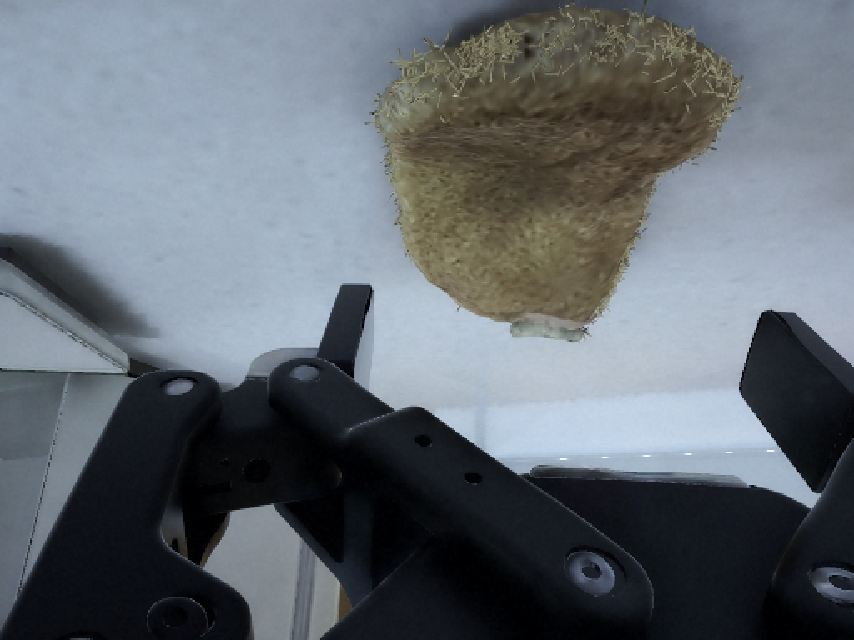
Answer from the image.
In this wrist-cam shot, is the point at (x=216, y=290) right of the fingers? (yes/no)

no

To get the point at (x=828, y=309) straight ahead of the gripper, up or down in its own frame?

down

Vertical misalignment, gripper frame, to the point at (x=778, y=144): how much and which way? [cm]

up by 3.4 cm

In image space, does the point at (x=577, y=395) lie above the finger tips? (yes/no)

no

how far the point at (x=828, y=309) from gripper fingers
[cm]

16.7 cm

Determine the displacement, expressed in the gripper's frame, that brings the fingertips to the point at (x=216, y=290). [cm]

left by 11.7 cm, down by 4.3 cm, forward by 10.9 cm

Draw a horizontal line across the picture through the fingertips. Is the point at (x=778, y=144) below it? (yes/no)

no

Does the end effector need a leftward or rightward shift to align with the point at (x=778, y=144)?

right

